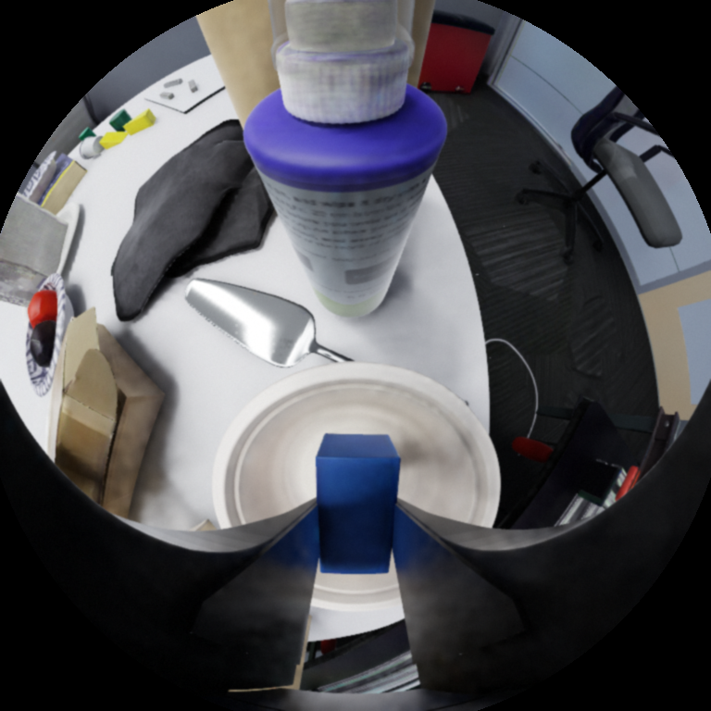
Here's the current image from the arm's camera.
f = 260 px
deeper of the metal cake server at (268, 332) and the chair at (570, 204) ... the chair
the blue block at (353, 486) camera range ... 8.1 centimetres
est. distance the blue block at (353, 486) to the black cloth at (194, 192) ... 23.0 centimetres
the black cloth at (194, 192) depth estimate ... 15.1 centimetres
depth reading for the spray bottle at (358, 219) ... 5.9 centimetres
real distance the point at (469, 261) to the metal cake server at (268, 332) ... 101.1 centimetres
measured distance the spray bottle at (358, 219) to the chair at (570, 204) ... 157.1 centimetres
